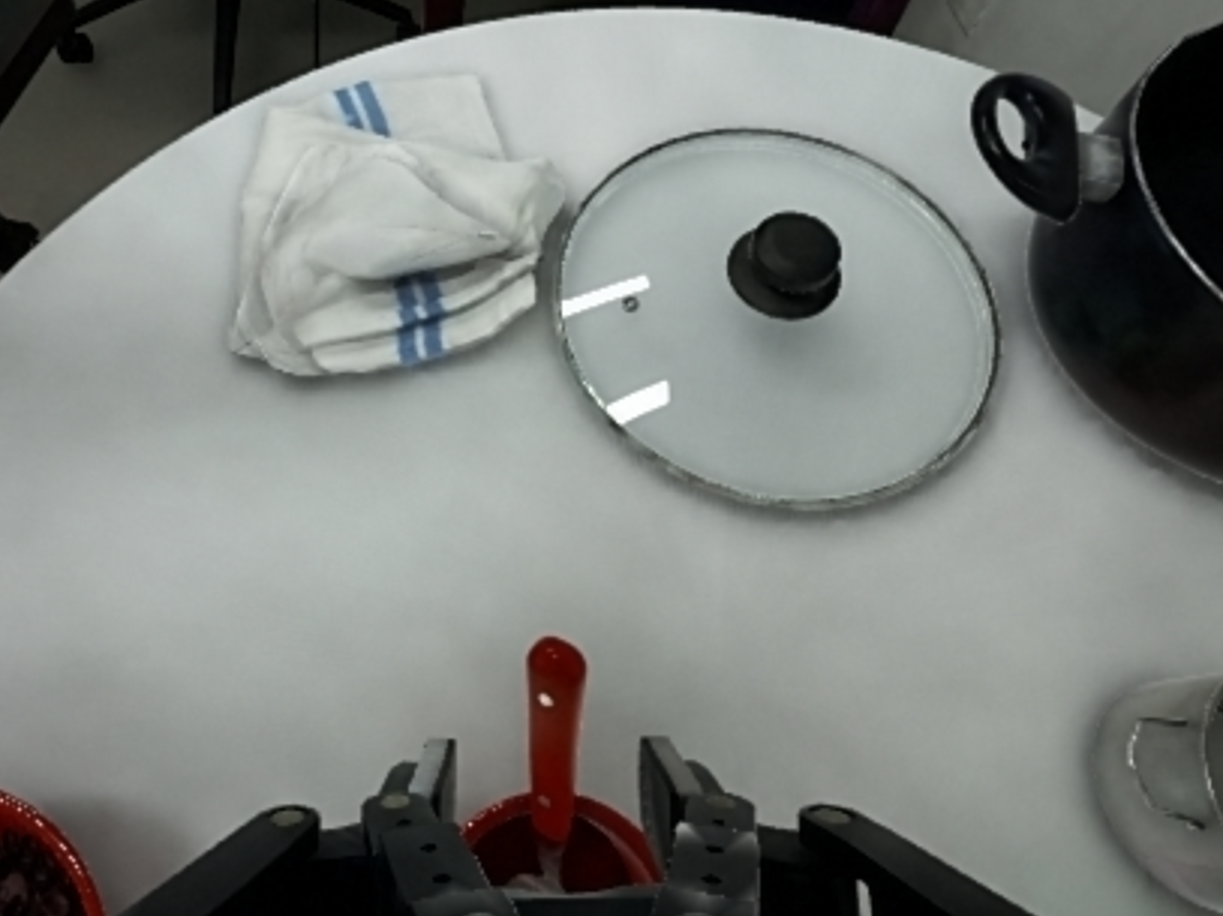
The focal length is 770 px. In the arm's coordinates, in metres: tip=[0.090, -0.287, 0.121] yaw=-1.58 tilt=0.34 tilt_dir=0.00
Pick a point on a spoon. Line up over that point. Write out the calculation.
Spoon: at (554, 662)
Going straight down, the gripper lands at: (539, 771)
Gap right in the image ≈ 0.004 m
Gap up in the image ≈ 0.027 m
Image right, in the arm's axes = (cos(yaw), sin(yaw)) = (cos(-1.58), sin(-1.58)) = (-0.009, -1.000)
Image up, in the arm's axes = (-sin(yaw), cos(yaw)) = (1.000, -0.009)
Move = gap right × image right + gap up × image up = 0.004 × (-0.009, -1.000) + 0.027 × (1.000, -0.009) = (0.027, -0.004) m
New position = tip + move = (0.090, -0.287) + (0.027, -0.004) = (0.117, -0.291) m
Length of the move = √(0.027² + (-0.004)²) = 0.027 m
Lined up already (within 0.02 m)? 0.027 ≥ 0.02, so no
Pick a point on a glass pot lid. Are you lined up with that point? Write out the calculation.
Glass pot lid: at (845, 379)
Going straight down, the gripper lands at: (539, 771)
Gap right in the image ≈ 0.162 m
Gap up in the image ≈ 0.180 m
Image right, in the arm's axes = (cos(yaw), sin(yaw)) = (cos(-1.58), sin(-1.58)) = (-0.009, -1.000)
Image up, in the arm's axes = (-sin(yaw), cos(yaw)) = (1.000, -0.009)
Move = gap right × image right + gap up × image up = 0.162 × (-0.009, -1.000) + 0.180 × (1.000, -0.009) = (0.179, -0.164) m
New position = tip + move = (0.090, -0.287) + (0.179, -0.164) = (0.269, -0.451) m
Length of the move = √(0.179² + (-0.164)²) = 0.243 m
Lined up (within 0.02 m)? 0.243 ≥ 0.02, so no
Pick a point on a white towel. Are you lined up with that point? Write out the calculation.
White towel: at (404, 232)
Going straight down, the gripper lands at: (539, 771)
Gap right in the image ≈ -0.066 m
Gap up in the image ≈ 0.268 m
Image right, in the arm's axes = (cos(yaw), sin(yaw)) = (cos(-1.58), sin(-1.58)) = (-0.009, -1.000)
Image up, in the arm's axes = (-sin(yaw), cos(yaw)) = (1.000, -0.009)
Move = gap right × image right + gap up × image up = -0.066 × (-0.009, -1.000) + 0.268 × (1.000, -0.009) = (0.269, 0.064) m
New position = tip + move = (0.090, -0.287) + (0.269, 0.064) = (0.359, -0.223) m
Length of the move = √(0.269² + 0.064²) = 0.277 m
Lined up (within 0.02 m)? 0.277 ≥ 0.02, so no
